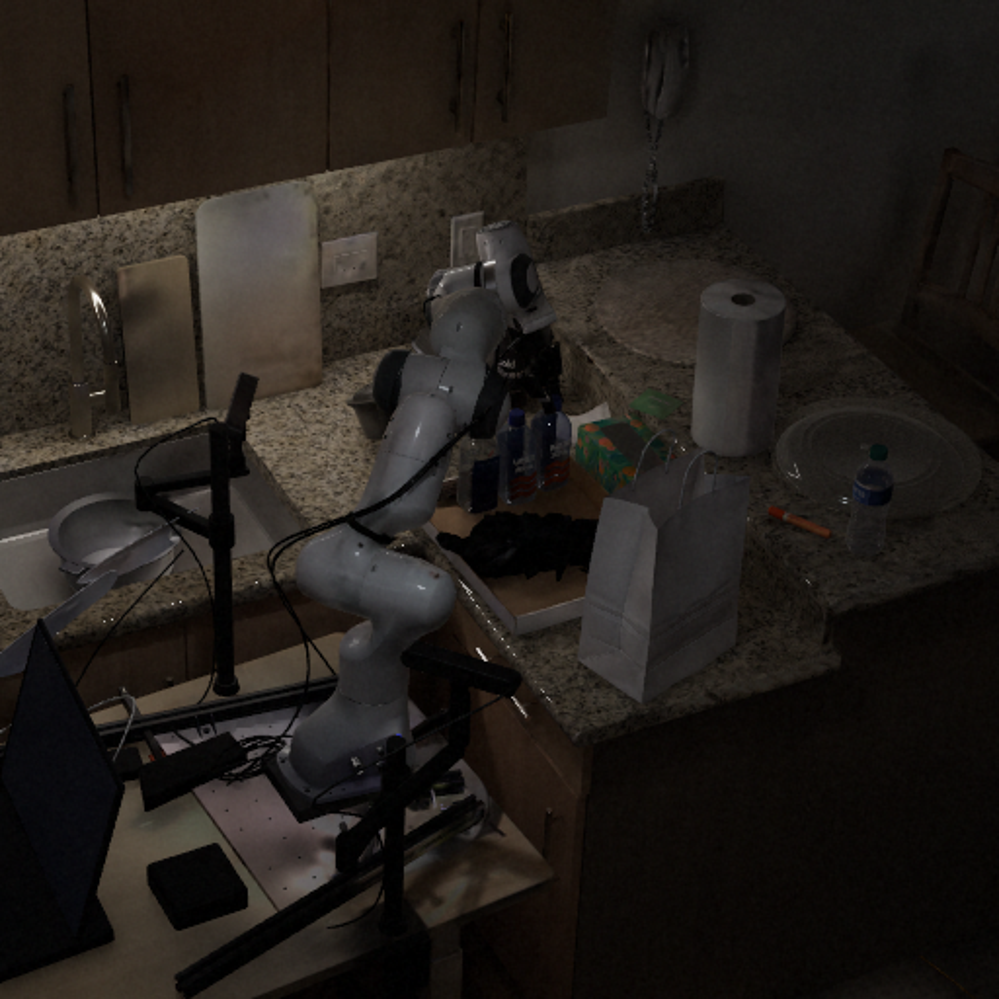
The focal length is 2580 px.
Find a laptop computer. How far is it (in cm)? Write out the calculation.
Pixel: (51, 720)
Edge pixels: (62, 661), (62, 959)
Apparent span = 959 - 661 = 298 px
Physical span ≈ 43.6 cm
Depth = focal length × physical span / apparent span = 2580 × 43.6 / 298 = 377.5 cm
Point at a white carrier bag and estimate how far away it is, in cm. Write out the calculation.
Pixel: (640, 619)
Edge pixels: (651, 700), (677, 458)
Apparent span = √((677 - 651)² + (700 - 458)²) = 243 px
Physical span ≈ 39.2 cm
Depth = focal length × physical span / apparent span = 2580 × 39.2 / 243 = 416.2 cm
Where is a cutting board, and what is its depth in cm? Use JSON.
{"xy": [278, 254], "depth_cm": 474.7}
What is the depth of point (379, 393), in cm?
398.6
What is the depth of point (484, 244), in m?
4.370
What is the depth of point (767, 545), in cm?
435.5
